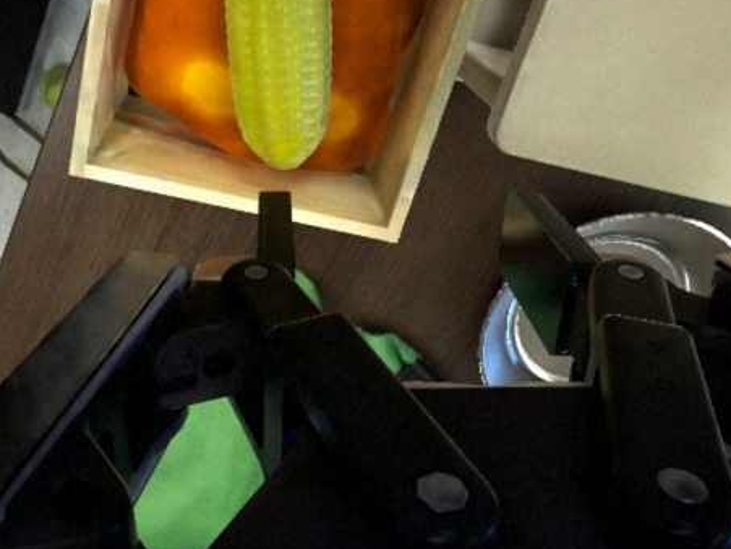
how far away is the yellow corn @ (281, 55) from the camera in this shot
The yellow corn @ (281, 55) sits about 20.8 cm away.
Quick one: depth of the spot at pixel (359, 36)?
Estimated at 23.8 cm.
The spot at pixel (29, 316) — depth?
34.7 cm.
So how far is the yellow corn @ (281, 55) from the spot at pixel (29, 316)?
About 21.8 cm.
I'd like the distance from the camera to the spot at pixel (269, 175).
About 25.9 cm from the camera.
